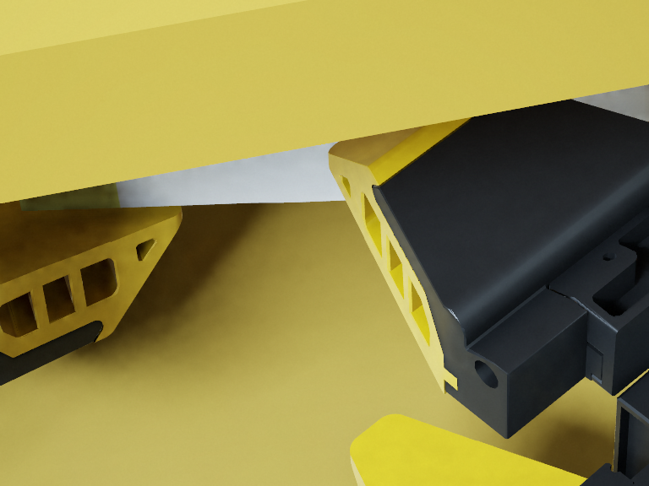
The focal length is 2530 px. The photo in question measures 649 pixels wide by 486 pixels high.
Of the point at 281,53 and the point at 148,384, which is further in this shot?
the point at 148,384

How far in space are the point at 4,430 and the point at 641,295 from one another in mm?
258

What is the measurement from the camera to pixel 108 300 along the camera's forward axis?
2.073ft

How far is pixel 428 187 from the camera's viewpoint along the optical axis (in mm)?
457

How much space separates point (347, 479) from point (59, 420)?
0.08 metres

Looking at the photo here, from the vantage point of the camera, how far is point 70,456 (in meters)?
0.66

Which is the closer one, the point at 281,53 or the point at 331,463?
the point at 281,53

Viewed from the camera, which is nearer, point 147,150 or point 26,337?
point 147,150

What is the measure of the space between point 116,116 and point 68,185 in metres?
0.01

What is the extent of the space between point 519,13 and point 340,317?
34.5cm

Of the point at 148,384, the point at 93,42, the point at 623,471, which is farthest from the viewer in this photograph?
the point at 148,384

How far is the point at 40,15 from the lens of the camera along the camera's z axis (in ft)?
1.11

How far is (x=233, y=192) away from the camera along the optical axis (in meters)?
0.63

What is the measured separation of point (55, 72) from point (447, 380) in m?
0.14

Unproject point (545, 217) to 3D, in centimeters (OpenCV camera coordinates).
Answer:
(3.9, -0.5, 45.0)

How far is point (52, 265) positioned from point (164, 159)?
27.0 cm

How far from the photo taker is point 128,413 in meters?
0.67

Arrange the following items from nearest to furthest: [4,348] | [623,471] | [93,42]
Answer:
[93,42], [623,471], [4,348]

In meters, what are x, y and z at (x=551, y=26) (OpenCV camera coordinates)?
(0.031, -0.030, 0.347)

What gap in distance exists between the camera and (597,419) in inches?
25.86

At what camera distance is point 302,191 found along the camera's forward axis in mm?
627

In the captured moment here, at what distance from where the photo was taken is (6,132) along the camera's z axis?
34.3 centimetres

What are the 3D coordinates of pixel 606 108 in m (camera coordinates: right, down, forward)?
(0.067, -0.032, 0.605)
